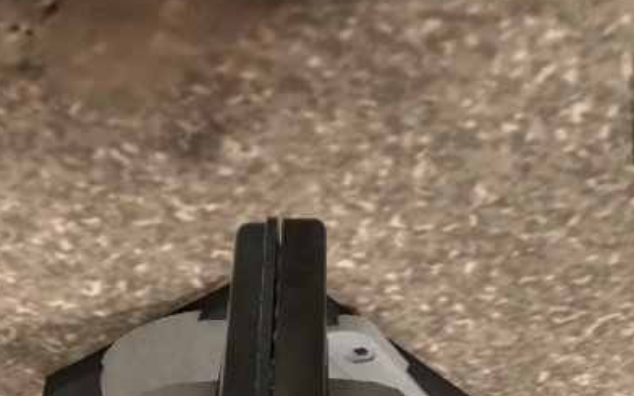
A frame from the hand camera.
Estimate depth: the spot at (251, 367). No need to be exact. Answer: ~11 cm
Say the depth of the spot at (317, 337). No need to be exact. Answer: ~12 cm
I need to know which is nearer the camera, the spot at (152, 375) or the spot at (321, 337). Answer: The spot at (321, 337)
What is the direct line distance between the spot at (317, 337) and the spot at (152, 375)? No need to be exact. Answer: ~35 cm
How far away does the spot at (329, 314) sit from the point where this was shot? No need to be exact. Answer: ~45 cm
